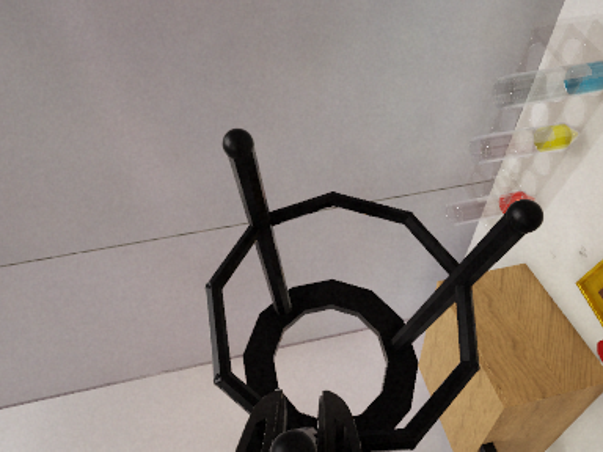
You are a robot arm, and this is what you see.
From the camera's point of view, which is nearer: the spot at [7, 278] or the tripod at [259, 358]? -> tripod at [259, 358]
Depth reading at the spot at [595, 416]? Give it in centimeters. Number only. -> 48.6
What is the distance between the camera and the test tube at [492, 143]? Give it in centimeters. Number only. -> 40.6
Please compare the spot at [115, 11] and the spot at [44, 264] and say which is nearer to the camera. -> spot at [115, 11]
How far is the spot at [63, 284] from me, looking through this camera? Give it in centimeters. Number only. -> 62.7
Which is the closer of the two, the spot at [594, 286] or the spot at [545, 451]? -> spot at [594, 286]
